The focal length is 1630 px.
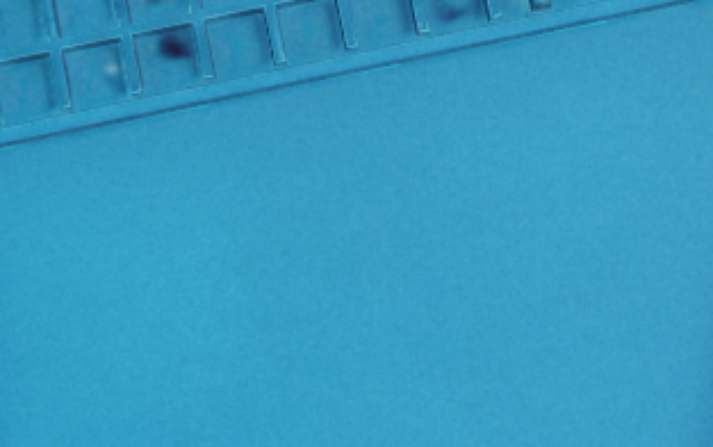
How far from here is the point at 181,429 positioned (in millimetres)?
157

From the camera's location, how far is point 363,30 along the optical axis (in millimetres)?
160

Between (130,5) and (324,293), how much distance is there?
0.03 m

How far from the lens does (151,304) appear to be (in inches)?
6.22

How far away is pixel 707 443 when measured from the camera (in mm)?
155

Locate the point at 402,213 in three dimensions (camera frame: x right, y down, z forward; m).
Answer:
(0.004, -0.001, 0.158)

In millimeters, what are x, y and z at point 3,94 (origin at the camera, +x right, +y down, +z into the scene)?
(-35, -13, 161)

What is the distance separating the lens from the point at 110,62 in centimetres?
16.1

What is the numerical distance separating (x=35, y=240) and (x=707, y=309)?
0.215 ft

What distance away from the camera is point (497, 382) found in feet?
0.51

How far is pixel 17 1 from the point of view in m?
0.16

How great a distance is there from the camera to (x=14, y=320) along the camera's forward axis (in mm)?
158

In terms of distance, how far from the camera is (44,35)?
16.1cm

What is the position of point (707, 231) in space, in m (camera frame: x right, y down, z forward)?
(0.034, 0.001, 0.157)
